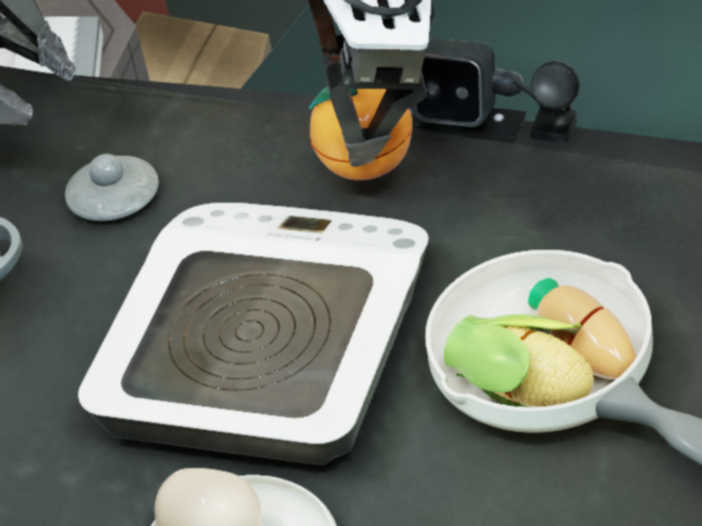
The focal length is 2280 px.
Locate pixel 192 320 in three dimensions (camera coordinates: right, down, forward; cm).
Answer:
(-8.6, 3.1, 123.7)

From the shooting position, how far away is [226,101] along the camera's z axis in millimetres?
1427

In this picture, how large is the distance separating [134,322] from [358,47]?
0.647 ft

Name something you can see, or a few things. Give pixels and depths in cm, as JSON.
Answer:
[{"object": "gray lid", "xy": [116, 191], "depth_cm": 135.7}, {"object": "stove", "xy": [267, 322], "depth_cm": 122.8}]

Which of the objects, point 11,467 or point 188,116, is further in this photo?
point 188,116

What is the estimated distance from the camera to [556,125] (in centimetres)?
135.9

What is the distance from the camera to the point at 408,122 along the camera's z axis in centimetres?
131.2

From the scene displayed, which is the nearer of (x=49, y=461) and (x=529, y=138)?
(x=49, y=461)

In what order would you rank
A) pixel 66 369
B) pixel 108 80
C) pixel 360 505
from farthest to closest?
pixel 108 80, pixel 66 369, pixel 360 505

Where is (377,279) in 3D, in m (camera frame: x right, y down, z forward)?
(0.015, 0.009, 1.241)

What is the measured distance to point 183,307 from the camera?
1.246 meters

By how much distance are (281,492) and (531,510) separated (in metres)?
0.130

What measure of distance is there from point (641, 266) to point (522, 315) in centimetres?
10.6

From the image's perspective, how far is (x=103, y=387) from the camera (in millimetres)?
1210

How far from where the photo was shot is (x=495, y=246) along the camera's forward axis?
1.298 m

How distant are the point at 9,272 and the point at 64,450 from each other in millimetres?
154

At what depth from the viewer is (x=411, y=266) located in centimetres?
124.5

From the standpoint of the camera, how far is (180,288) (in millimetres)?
1257
